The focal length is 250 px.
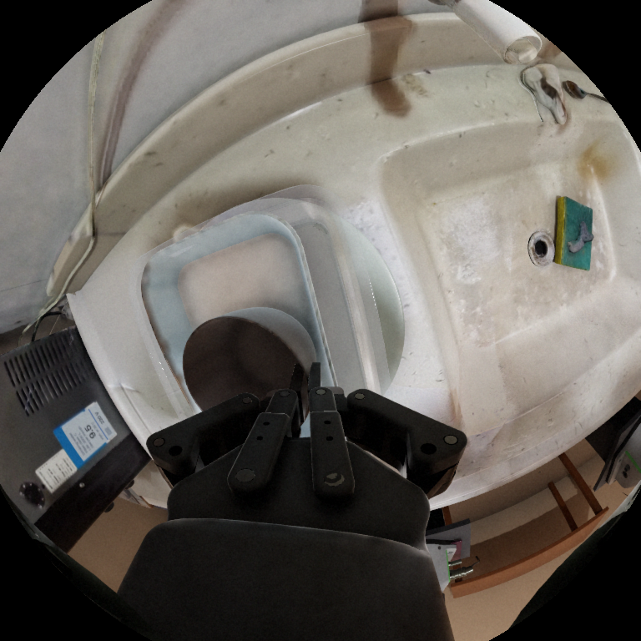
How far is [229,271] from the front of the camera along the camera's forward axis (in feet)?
0.650

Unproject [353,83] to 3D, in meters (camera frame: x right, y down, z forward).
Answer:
(0.031, -0.225, 0.159)

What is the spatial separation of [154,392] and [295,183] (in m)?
0.347

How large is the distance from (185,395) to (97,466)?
297 millimetres

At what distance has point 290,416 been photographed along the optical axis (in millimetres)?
100

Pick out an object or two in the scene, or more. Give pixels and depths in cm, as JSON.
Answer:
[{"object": "metal drain", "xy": [537, 240], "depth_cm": 27.1}, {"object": "thin hose", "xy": [92, 180], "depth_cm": 13.0}]

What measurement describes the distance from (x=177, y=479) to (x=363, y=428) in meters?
0.085

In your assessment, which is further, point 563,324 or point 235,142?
point 563,324

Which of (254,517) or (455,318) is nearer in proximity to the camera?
(254,517)

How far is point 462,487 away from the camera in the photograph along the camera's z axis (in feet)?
0.851

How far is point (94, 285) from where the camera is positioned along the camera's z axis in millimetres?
281

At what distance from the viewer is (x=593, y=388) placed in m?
0.201

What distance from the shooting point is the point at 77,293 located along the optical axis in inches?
11.28

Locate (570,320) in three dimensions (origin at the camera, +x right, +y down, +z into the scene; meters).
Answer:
(0.413, -0.001, 0.264)

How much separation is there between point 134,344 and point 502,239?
0.557 metres

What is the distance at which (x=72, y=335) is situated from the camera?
283mm

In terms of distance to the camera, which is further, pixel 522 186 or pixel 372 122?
pixel 522 186

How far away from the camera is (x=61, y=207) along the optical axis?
0.448 ft
